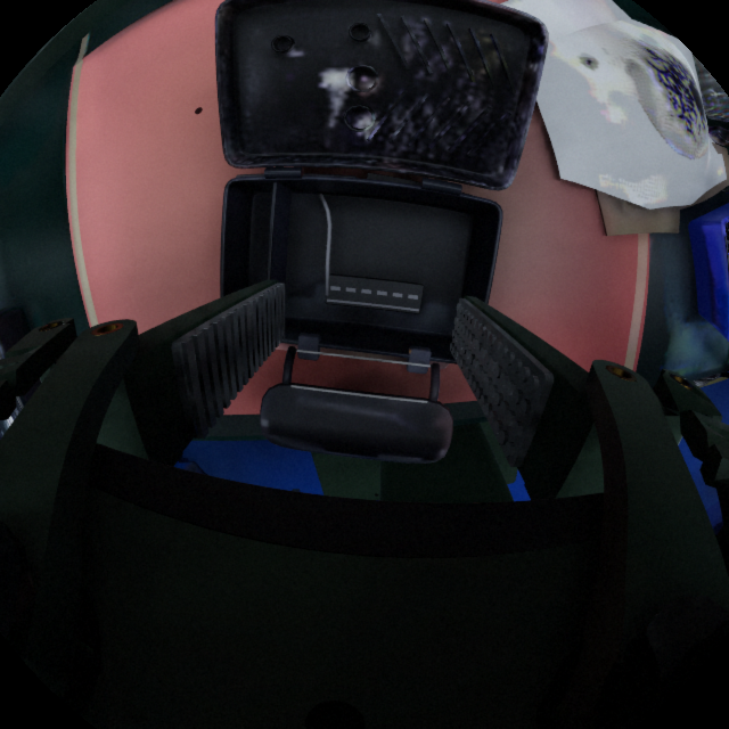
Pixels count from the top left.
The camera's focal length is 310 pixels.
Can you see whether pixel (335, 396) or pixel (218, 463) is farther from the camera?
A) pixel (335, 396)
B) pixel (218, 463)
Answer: B)
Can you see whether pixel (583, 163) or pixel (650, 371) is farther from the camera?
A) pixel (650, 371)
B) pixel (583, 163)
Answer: A)
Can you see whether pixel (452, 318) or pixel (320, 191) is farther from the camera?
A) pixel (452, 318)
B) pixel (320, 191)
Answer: A)
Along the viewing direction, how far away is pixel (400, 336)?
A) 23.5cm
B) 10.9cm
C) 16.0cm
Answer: C)
